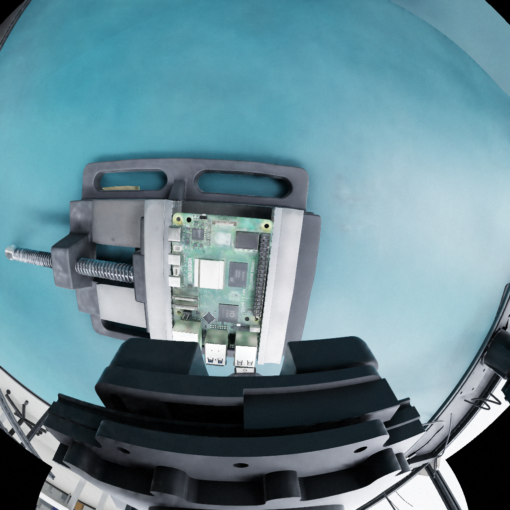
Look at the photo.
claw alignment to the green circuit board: 1.2 centimetres to the left, 7.8 centimetres up
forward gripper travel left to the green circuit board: 1.2 centimetres
